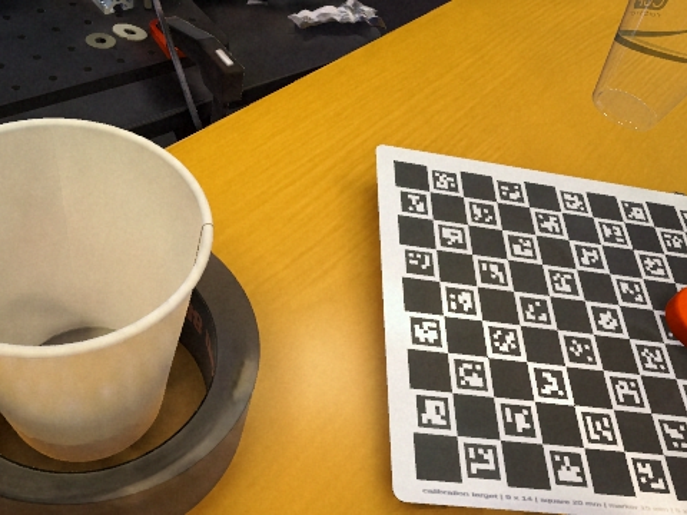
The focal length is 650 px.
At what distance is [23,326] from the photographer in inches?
10.15

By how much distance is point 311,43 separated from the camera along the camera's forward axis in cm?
55.8

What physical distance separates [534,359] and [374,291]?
0.278 ft

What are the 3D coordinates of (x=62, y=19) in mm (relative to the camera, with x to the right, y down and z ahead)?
(-212, -180, 484)

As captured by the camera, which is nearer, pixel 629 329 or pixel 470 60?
pixel 629 329

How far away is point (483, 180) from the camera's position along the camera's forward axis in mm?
379

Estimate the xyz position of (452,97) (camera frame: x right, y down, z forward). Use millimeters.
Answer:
(78, -113, 464)

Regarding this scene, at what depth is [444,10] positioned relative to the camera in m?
0.542

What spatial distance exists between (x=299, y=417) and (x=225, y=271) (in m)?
0.073

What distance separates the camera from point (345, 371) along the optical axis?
302mm

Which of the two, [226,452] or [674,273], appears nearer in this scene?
[226,452]

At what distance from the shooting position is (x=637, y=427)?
1.006ft

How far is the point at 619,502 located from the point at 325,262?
0.570 feet

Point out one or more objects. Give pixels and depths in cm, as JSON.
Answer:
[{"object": "white cup", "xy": [79, 208], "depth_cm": 23.6}]

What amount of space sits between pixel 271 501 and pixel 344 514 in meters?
0.030

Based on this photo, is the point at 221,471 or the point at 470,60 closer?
the point at 221,471

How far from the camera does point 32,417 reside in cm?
20.6

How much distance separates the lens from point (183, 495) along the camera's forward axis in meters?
0.229
